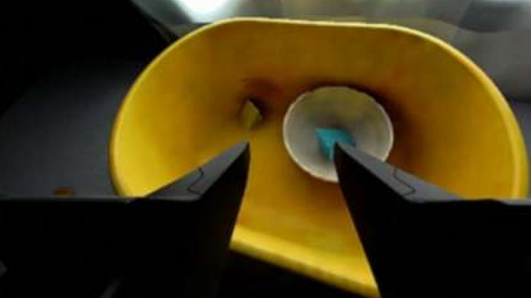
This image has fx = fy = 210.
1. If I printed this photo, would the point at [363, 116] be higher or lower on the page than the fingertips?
higher
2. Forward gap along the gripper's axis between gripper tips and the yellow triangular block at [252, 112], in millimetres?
about 189 mm
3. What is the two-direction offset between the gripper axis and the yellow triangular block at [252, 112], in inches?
left by 1.9 in and down by 1.8 in
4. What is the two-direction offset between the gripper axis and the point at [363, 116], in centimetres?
right by 9.9 cm and down by 3.9 cm
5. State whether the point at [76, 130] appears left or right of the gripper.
left
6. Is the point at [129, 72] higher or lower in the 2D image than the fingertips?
higher
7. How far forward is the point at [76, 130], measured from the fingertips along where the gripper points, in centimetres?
about 22.8 cm
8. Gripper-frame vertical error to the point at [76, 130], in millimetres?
down by 97 mm
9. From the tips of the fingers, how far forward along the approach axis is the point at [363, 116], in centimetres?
about 15.8 cm
